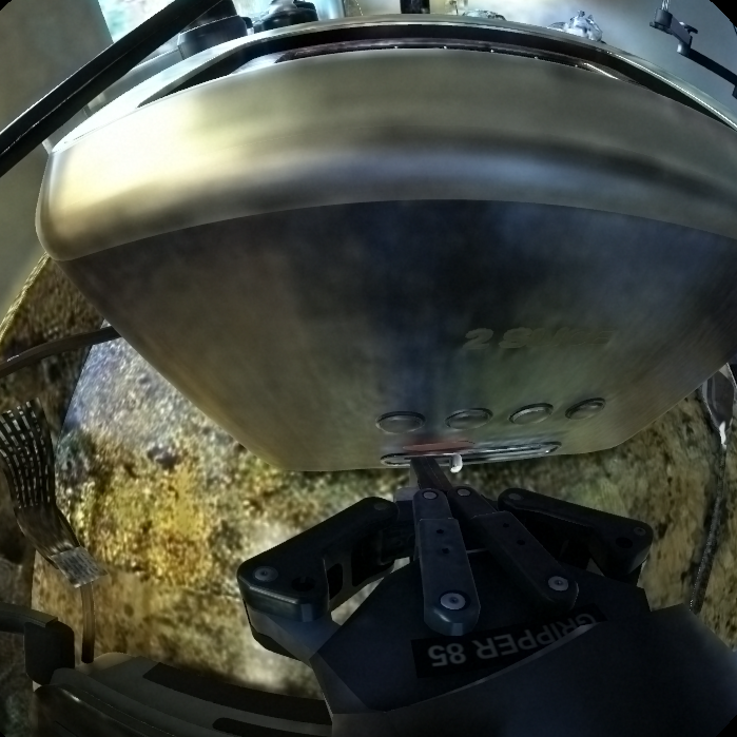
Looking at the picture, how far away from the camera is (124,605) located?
16.0cm

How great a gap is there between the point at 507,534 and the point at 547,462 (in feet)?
0.443

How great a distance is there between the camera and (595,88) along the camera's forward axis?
0.035m

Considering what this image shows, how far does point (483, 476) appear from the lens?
0.195 meters

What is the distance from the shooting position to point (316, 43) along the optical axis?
11.8cm

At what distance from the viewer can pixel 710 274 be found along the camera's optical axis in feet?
0.172

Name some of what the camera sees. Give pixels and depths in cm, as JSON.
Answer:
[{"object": "small silver utensil", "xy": [717, 407], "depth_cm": 19.2}, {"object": "silver bread toaster", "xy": [289, 304], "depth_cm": 6.8}]

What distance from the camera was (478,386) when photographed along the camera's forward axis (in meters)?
0.098

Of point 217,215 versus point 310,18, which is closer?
point 217,215

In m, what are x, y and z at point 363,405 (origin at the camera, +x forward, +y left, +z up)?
(0.109, 0.002, -0.012)

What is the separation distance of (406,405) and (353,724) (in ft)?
0.288

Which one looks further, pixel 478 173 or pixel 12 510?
pixel 12 510

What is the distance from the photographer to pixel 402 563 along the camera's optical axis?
0.571 feet

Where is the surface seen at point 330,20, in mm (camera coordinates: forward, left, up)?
(116, 18, 178)

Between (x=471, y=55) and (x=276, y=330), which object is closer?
(x=471, y=55)

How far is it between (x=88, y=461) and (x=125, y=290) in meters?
0.253

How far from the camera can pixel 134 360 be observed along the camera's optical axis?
0.862 feet

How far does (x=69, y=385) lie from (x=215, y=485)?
19.6 cm
